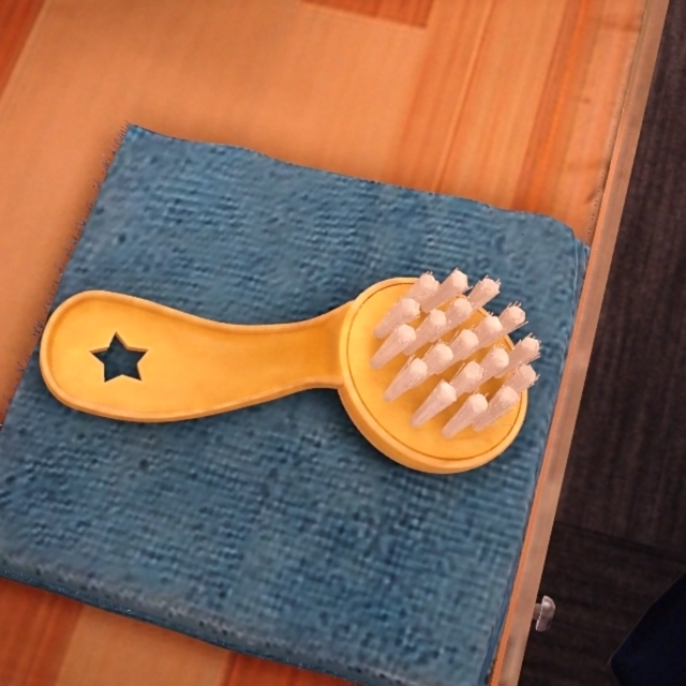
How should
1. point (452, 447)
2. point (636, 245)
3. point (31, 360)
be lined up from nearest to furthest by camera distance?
1. point (452, 447)
2. point (31, 360)
3. point (636, 245)

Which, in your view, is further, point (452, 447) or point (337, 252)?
point (337, 252)

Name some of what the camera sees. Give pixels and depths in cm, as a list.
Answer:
- yellow brush (416, 409): 26.6 cm

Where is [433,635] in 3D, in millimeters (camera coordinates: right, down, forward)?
(17, 55, 266)

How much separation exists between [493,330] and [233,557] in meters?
0.067

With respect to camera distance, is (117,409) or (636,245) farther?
(636,245)

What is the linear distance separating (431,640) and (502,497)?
1.25 inches

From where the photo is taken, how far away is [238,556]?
0.272 meters

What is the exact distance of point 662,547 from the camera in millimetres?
815

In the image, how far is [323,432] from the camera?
0.927ft

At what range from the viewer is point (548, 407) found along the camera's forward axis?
285 mm

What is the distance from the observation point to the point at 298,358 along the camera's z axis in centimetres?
27.5

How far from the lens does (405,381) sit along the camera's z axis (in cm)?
25.5

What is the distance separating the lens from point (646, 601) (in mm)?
802

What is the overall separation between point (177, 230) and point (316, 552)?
0.077m

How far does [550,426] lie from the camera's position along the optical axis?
28.8 cm

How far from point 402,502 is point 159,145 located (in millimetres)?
95

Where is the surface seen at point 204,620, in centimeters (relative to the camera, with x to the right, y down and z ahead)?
(-2.6, 5.3, 26.7)
